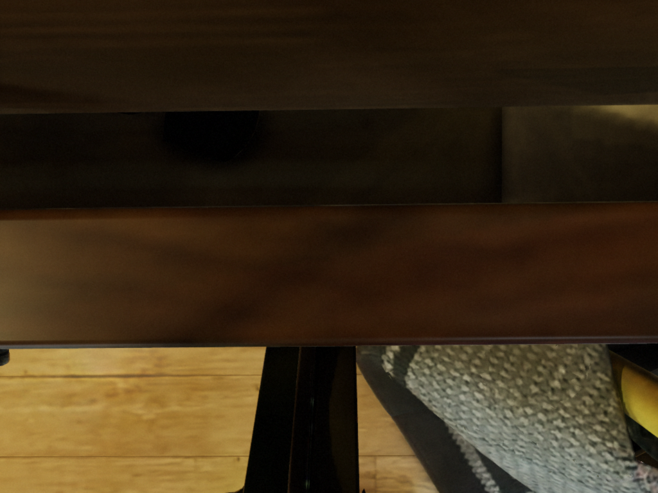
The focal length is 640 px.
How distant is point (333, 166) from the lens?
9.74 inches

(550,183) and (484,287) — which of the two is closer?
(484,287)

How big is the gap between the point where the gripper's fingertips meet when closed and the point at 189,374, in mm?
1004

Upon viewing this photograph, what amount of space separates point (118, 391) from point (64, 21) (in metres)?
1.108

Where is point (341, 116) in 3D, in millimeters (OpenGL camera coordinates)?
(5, 50, -247)

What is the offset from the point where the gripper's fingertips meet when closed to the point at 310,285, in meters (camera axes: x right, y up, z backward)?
(0.001, 0.015, 0.027)

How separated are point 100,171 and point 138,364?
868 millimetres

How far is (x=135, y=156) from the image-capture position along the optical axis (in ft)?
0.815

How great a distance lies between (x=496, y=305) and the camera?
0.230 ft

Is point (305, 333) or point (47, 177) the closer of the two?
point (305, 333)

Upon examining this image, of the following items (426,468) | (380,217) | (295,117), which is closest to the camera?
(380,217)

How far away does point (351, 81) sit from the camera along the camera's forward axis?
0.051 metres

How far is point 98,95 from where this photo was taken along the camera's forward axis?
0.056 meters

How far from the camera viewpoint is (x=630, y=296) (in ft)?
0.229

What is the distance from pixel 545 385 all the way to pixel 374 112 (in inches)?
27.50

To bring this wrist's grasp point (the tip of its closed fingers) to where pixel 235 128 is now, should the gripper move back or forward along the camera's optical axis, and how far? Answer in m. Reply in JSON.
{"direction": "forward", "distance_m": 0.139}

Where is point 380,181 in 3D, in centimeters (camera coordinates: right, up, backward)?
(2.0, 2.5, -24.8)

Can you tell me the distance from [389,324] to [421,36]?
3.8 centimetres

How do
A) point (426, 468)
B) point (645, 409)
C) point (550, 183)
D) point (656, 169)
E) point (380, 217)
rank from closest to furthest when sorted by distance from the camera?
point (380, 217) < point (656, 169) < point (550, 183) < point (645, 409) < point (426, 468)

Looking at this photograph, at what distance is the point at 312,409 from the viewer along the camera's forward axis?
7.7 cm

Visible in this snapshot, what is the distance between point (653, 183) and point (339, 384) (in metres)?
0.084

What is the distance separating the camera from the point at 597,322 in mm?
70

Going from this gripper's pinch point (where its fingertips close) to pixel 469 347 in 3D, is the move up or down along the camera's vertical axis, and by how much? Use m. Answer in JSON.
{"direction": "down", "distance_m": 0.129}

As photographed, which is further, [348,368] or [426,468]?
[426,468]

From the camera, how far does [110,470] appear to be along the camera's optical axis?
1068 mm

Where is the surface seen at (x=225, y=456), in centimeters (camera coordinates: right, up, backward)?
(-17.2, -34.7, -106.1)

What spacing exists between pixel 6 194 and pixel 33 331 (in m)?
0.204
